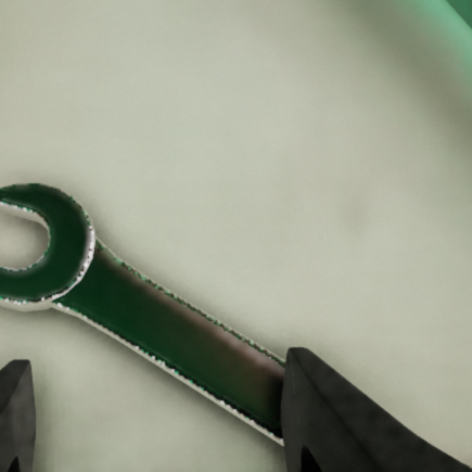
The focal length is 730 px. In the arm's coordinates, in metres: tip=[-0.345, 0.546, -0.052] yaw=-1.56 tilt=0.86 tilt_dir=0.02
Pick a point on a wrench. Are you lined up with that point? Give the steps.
Wrench: pixel (221, 354)
Going straight down, the gripper lands at: (157, 393)
Gap right in the picture ~ 0.011 m
Gap up in the picture ~ 0.005 m
Picture right, in the arm's axes = (cos(yaw), sin(yaw)) = (cos(-1.56), sin(-1.56)) = (0.011, -1.000)
Picture up, in the arm's axes = (-sin(yaw), cos(yaw)) = (1.000, 0.011)
Move = gap right * picture right + gap up * picture up = 0.011 * (0.011, -1.000) + 0.005 * (1.000, 0.011) = (0.005, -0.011) m
Target = tip + move = (-0.345, 0.546) + (0.005, -0.011) = (-0.340, 0.535) m
Length of the move = sqrt(0.005**2 + (-0.011)**2) = 0.012 m
Lined up (within 0.02 m)? 0.012 < 0.02, so yes
